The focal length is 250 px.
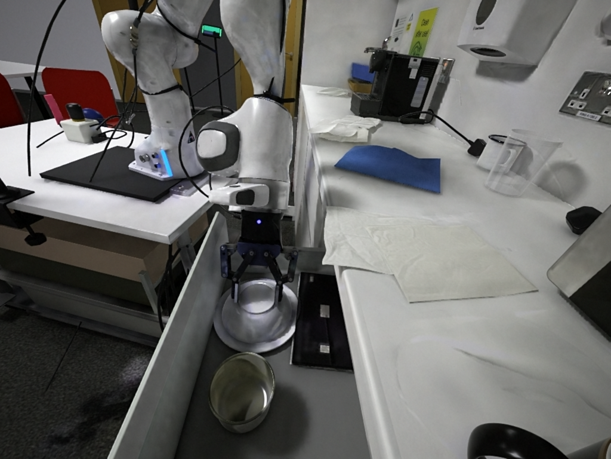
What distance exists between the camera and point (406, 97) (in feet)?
3.44

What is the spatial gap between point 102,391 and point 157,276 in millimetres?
550

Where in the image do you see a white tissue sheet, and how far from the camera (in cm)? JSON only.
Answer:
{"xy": [466, 265], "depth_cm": 35.9}

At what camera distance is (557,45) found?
626mm

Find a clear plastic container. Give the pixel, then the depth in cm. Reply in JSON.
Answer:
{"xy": [512, 174], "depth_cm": 55.7}

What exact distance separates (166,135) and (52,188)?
335mm

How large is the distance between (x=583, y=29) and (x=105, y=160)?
133.2 centimetres

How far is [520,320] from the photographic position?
0.967ft

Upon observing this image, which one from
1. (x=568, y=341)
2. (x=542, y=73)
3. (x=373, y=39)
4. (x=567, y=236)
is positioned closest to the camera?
(x=568, y=341)

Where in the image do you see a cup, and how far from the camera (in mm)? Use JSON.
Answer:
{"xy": [236, 379], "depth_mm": 388}

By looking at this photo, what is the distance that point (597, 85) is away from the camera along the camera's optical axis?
0.54 meters

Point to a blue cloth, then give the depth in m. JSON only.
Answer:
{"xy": [412, 167], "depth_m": 0.656}

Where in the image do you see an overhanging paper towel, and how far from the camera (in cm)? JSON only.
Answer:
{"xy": [345, 240], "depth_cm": 38.3}

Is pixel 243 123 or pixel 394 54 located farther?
pixel 394 54

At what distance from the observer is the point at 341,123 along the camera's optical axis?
94.6 cm

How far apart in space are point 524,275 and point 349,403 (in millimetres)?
320

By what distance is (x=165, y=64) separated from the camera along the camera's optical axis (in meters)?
0.60

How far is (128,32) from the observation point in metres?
0.52

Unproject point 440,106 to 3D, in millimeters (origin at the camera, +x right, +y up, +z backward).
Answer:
(593, 543, -1095)

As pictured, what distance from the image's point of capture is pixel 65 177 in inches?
27.45

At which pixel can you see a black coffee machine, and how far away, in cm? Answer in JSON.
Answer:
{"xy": [406, 81], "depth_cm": 101.3}

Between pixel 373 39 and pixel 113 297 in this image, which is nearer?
pixel 113 297

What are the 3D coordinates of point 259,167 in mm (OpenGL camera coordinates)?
(-72, 98, -390)
